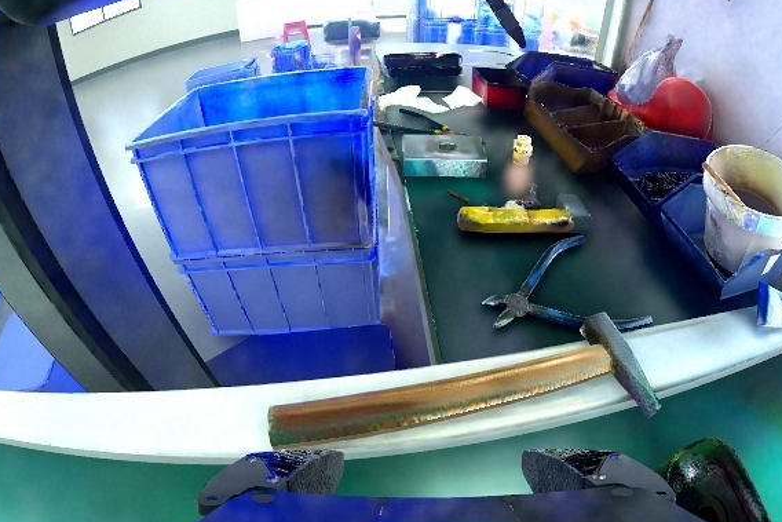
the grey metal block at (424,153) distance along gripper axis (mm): 232
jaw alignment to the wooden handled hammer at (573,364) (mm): 96 right, then 44 up
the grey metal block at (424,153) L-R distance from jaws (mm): 5 left
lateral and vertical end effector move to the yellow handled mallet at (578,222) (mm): 160 right, then 186 up
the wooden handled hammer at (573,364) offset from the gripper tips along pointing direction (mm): 54
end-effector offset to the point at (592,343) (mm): 121 right, then 57 up, then 75 forward
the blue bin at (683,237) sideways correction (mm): 273 right
